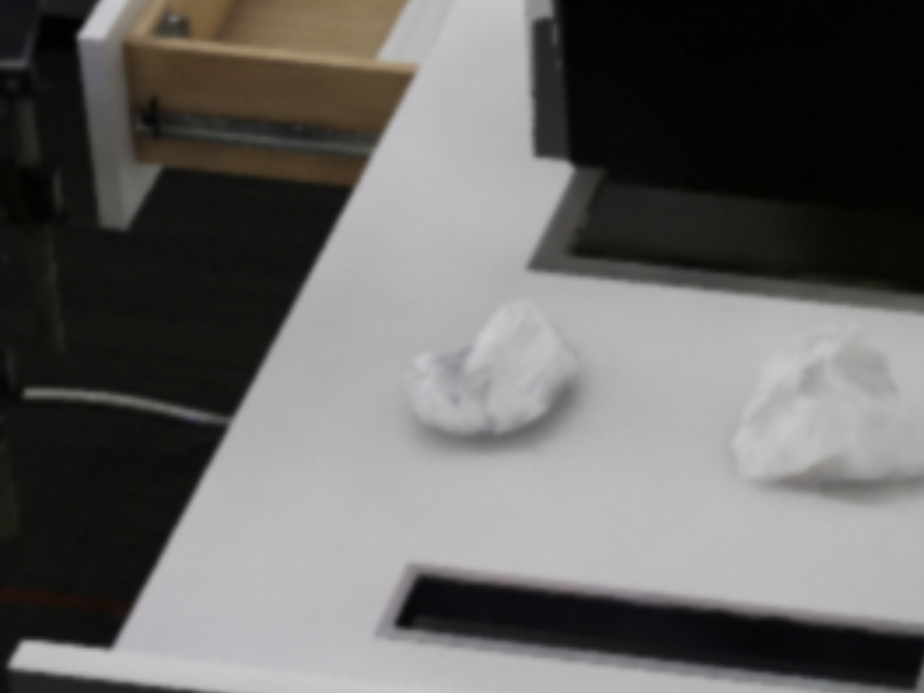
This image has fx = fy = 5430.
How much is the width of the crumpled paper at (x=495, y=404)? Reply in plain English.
My estimate is 0.06m.
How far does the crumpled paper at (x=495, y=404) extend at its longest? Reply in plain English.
0.10m or so.
